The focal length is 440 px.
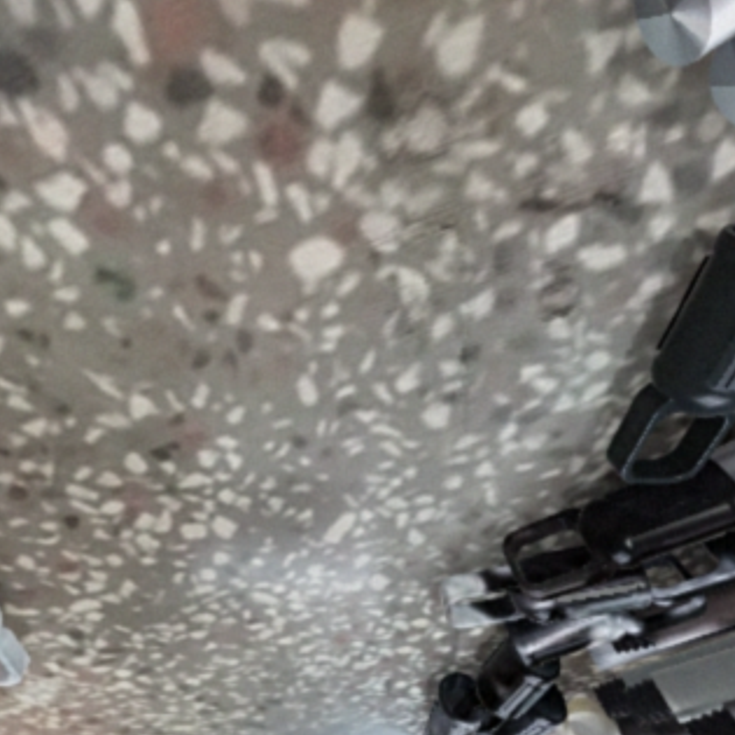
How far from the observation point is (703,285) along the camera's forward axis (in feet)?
0.443

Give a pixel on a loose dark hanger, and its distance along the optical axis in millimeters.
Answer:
(456, 731), 244 millimeters

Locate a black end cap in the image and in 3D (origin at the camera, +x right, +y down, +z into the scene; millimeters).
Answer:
(733, 332), at (89, -5, 130)

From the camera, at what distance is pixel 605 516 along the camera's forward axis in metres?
0.176

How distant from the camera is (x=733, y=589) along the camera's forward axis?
0.212m

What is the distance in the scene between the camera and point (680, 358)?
14.0 centimetres

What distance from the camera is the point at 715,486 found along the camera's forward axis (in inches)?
6.67

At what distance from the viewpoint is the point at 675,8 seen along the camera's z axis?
0.327 ft

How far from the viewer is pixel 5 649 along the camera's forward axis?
0.549 ft
